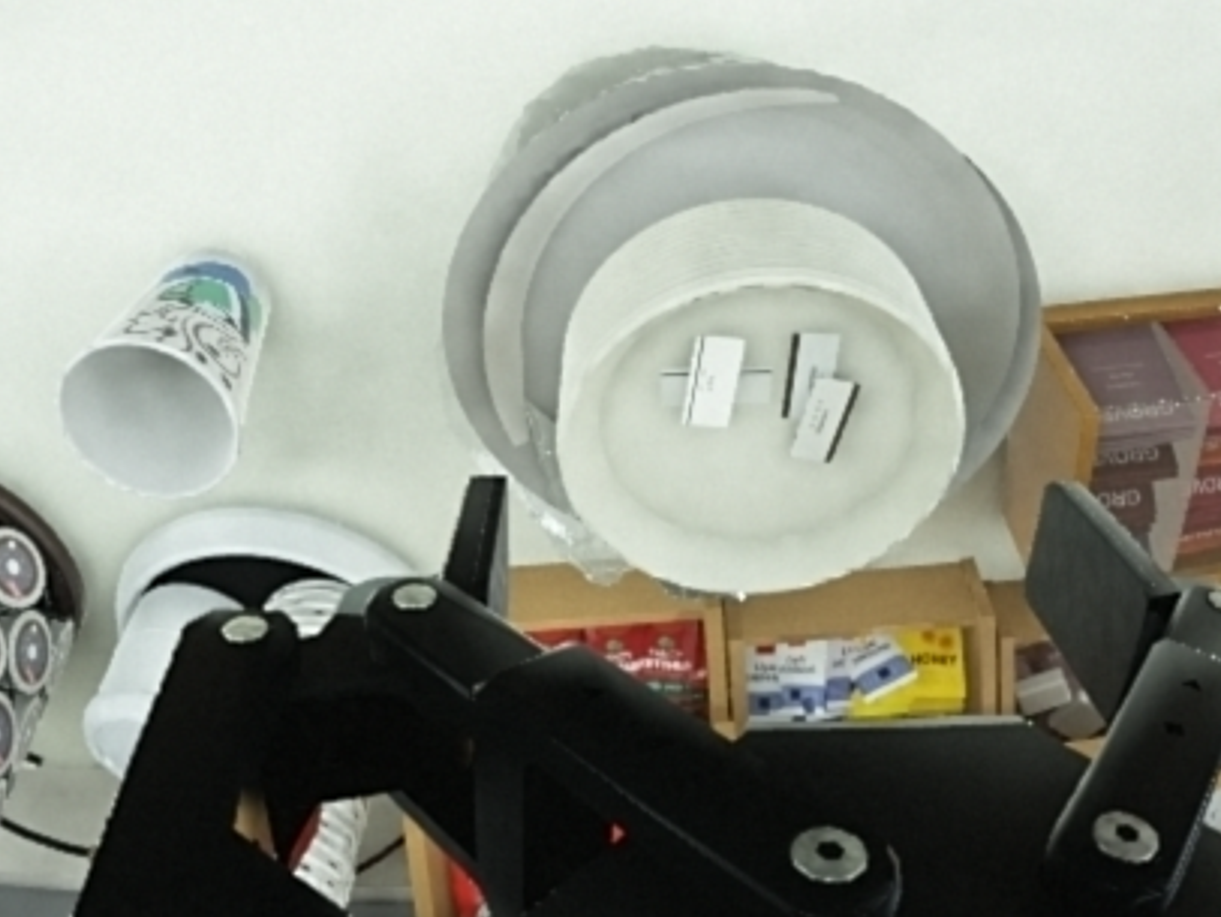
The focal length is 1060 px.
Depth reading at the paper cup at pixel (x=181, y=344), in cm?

41.5 cm

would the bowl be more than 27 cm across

no

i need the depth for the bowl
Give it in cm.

41.3 cm

